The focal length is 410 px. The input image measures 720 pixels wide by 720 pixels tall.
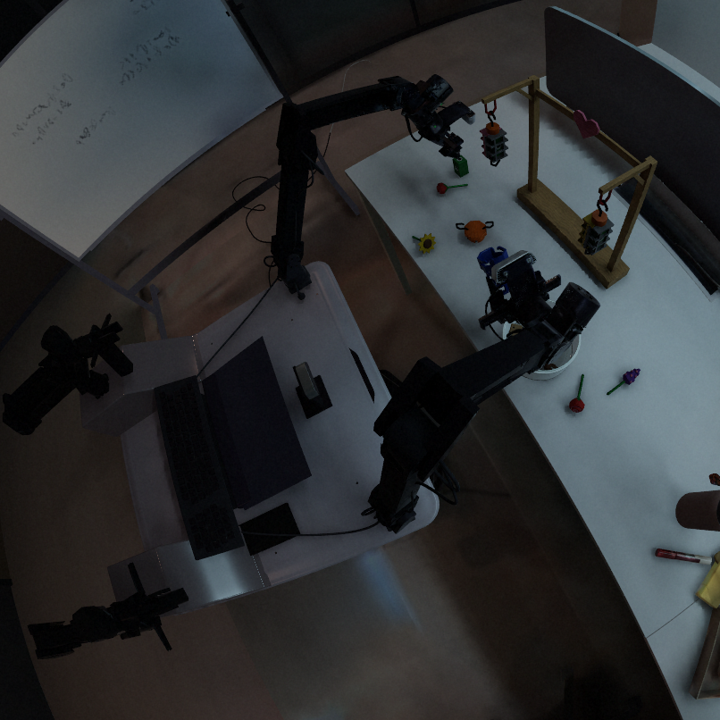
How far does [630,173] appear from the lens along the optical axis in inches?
18.51

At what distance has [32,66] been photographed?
2.782 feet

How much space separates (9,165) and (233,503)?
1576 millimetres

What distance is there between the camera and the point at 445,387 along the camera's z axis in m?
0.409

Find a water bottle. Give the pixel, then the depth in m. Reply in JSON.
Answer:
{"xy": [694, 511], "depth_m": 0.511}

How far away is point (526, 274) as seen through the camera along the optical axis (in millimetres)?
604

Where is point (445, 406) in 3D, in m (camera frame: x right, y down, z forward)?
(0.089, 0.049, 0.418)

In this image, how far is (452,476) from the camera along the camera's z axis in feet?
1.371

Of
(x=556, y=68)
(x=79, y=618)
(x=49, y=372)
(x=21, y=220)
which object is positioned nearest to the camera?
(x=79, y=618)

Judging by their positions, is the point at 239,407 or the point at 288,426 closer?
the point at 288,426

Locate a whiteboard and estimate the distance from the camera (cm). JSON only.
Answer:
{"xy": [154, 7], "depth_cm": 93.6}

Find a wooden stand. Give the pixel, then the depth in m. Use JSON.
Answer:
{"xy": [542, 196], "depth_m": 0.874}

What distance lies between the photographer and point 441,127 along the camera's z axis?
81.8cm

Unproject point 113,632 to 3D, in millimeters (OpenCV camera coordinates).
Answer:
(-445, 475, 518)

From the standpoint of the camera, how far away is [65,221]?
1431mm

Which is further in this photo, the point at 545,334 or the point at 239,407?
the point at 239,407

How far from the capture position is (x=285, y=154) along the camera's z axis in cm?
71.1

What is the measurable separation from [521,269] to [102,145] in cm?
163.5

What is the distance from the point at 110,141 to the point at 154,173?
10.49 inches

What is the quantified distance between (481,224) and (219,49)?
125.4 cm
